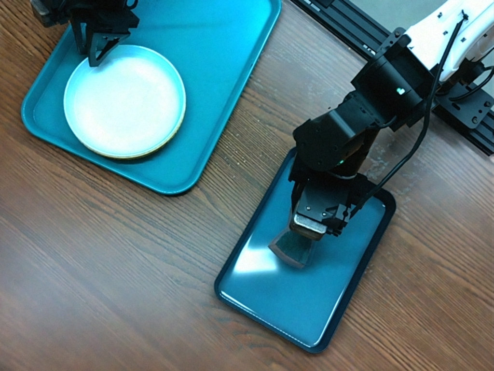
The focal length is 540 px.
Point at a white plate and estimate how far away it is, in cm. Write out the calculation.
Pixel: (104, 109)
Edge pixels: (68, 123), (181, 79)
Size in pixels = sqrt((181 - 68)**2 + (123 - 79)**2) = 121 px
Actual size ~ 18.5 cm
Distance from the camera = focal length * actual size / size in pixels = 540 * 18.5 / 121 = 82.6 cm
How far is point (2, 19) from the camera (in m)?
0.897
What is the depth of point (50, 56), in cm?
86.6
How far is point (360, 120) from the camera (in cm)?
57.8
